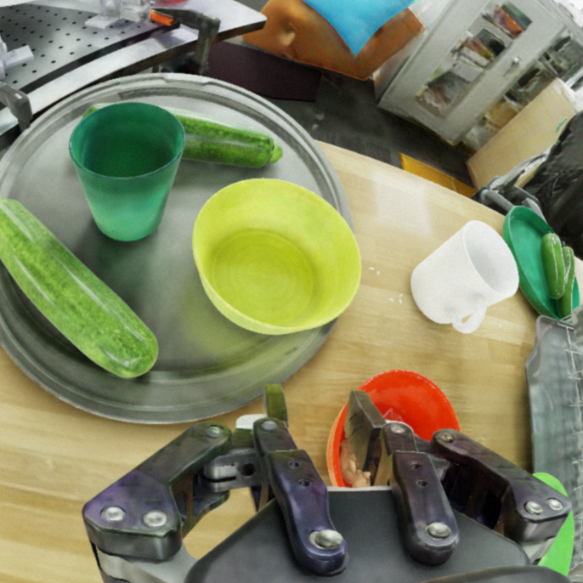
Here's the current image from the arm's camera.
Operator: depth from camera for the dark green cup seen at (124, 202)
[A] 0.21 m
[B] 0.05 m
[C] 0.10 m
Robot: A
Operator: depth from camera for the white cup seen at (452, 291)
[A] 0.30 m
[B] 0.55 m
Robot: A
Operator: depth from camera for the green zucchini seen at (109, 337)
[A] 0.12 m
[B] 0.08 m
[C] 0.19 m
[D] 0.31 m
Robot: C
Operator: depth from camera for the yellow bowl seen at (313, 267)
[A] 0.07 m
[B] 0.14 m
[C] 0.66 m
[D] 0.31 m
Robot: D
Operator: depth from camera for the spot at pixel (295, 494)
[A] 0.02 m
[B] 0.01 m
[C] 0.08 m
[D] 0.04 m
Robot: C
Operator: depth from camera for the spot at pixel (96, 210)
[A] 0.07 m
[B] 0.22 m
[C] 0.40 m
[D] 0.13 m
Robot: B
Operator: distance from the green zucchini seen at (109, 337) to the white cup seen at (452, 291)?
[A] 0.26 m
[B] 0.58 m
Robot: A
